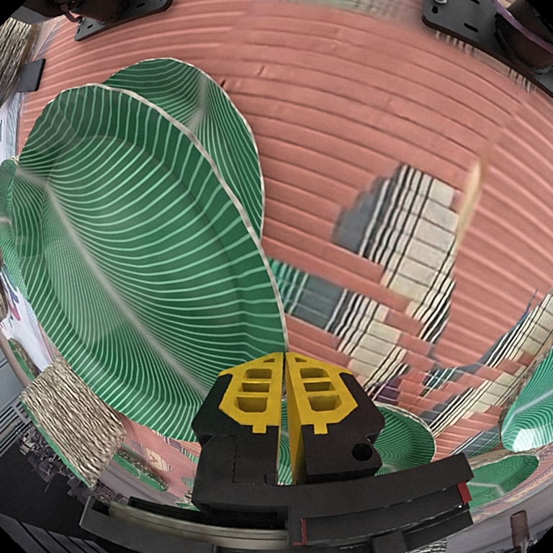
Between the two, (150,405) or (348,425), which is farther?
(150,405)

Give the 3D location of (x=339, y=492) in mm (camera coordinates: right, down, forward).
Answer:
(14, 48, 41)

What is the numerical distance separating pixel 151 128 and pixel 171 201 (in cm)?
4.4

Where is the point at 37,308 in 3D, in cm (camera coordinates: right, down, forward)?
(-29.2, 3.9, 21.6)

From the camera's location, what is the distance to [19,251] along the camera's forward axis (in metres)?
0.186

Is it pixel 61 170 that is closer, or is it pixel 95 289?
pixel 61 170

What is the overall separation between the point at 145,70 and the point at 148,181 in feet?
0.555

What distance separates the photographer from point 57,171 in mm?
150

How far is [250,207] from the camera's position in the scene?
0.708ft

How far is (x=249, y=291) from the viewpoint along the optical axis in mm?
133

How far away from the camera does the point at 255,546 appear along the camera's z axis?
0.033 m

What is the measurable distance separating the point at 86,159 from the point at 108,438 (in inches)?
26.62

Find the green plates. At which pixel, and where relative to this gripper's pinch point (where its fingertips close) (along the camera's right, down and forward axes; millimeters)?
(111, 204), offset (-117, -93, 18)

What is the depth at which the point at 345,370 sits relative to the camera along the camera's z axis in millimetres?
100

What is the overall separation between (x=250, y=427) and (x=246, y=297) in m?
0.083

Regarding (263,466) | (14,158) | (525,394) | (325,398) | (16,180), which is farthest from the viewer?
(14,158)

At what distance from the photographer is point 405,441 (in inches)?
11.58

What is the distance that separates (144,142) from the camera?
11.6 cm
